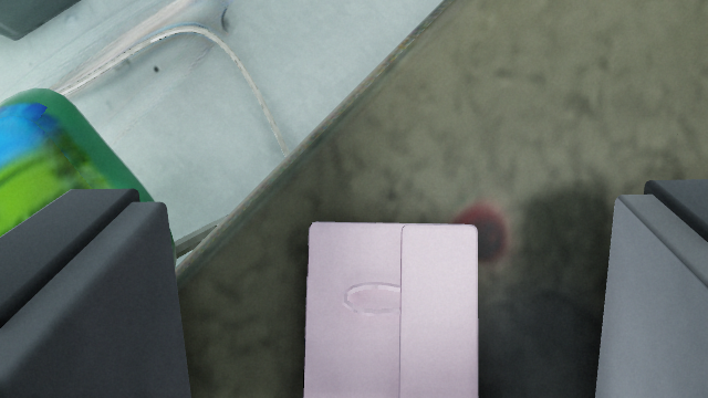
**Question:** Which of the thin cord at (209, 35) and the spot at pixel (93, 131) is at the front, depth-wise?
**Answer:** spot at pixel (93, 131)

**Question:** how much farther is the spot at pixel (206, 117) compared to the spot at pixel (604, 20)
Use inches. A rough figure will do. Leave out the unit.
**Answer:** 11

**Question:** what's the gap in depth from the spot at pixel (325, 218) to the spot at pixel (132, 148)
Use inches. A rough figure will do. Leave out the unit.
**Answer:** 11

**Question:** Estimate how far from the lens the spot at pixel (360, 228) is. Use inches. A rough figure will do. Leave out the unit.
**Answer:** 3

